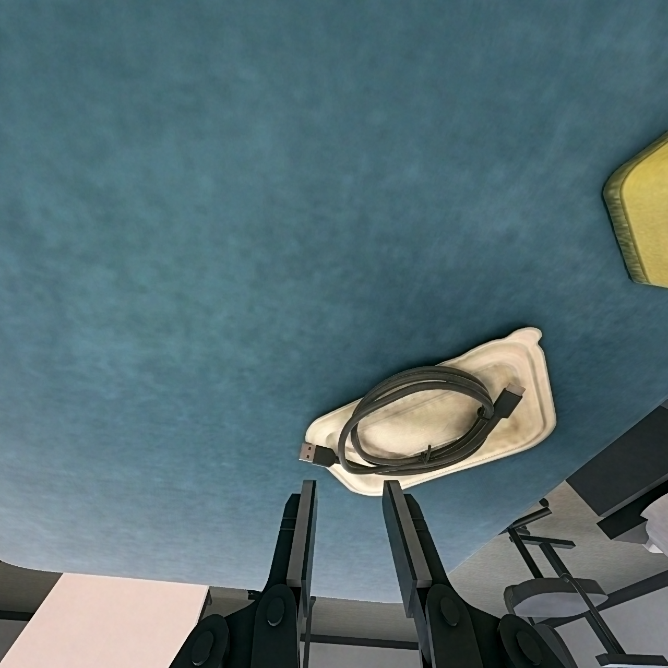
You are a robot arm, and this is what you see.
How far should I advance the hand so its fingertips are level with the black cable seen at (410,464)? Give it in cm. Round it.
About 7 centimeters.
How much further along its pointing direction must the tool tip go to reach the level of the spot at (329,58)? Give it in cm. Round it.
Approximately 3 centimeters.
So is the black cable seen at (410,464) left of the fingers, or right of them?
Looks like right.
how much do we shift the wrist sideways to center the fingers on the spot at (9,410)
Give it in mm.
Estimate: 287 millimeters to the left.
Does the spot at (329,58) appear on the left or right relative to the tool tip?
It's left for the spot at (329,58).
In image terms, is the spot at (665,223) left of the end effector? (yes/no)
No.
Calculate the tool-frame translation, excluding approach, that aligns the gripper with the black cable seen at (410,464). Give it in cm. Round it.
It's 6 centimeters to the right and 5 centimeters down.
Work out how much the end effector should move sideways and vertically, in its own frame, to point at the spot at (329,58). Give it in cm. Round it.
The in-plane displacement from the gripper axis to the spot at (329,58) amounts to 1 centimeter to the left and 19 centimeters up.
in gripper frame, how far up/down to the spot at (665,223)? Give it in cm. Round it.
In the gripper frame, the vertical correction needed to align with the spot at (665,223) is 13 centimeters up.
